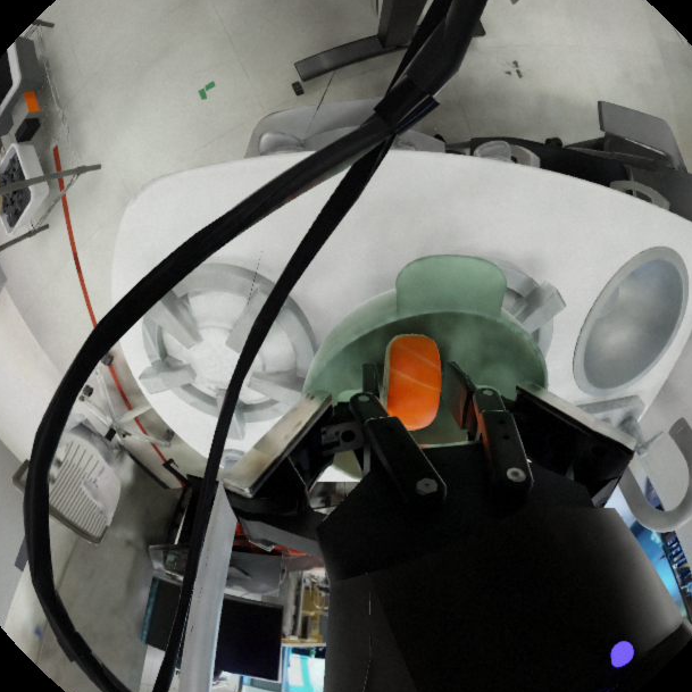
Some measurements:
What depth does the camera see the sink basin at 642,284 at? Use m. Its depth is about 0.216 m.
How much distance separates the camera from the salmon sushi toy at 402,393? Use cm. Approximately 14.4 cm.
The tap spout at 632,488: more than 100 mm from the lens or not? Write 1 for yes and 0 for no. 1
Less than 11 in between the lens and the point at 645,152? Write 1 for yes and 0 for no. 0
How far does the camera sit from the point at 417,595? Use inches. Looks like 1.4 in.
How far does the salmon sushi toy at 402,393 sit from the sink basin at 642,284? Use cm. Close to 30.6 cm.
